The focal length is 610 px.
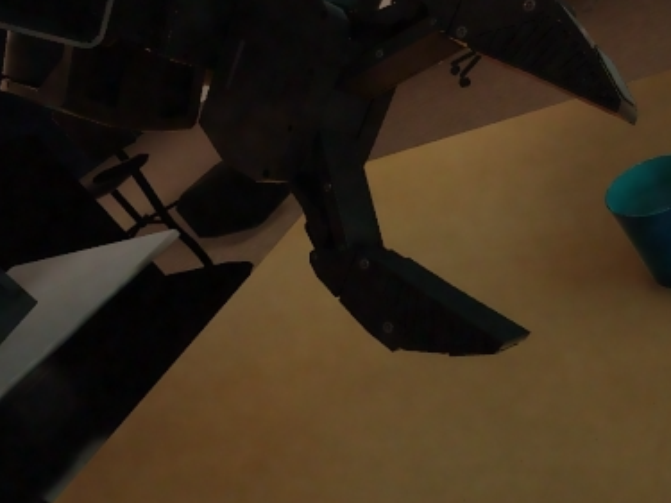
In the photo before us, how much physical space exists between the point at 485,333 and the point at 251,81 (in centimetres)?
14.5

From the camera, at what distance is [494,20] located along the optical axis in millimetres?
216

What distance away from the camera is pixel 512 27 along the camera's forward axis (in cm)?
21.3

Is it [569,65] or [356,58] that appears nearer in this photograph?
[569,65]

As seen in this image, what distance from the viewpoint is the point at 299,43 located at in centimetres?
25.6

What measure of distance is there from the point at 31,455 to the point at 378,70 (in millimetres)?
1159

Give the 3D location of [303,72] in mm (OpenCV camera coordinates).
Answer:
(-11, -72, 255)

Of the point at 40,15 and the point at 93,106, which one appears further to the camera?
the point at 93,106

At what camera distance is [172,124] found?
15.78 inches

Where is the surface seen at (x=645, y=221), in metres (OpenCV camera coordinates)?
(0.216, -0.021, 0.394)

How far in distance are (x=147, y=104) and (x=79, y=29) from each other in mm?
129

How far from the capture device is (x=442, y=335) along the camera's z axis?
234 mm

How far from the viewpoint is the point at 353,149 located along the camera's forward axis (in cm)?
28.5

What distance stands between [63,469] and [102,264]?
38.4cm

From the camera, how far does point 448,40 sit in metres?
0.242

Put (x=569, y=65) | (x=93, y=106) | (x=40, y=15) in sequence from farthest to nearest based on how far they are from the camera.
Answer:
(x=93, y=106) → (x=40, y=15) → (x=569, y=65)

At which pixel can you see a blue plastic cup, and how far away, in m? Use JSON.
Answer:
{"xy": [670, 190], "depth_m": 0.442}

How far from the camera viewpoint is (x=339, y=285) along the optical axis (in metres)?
0.266
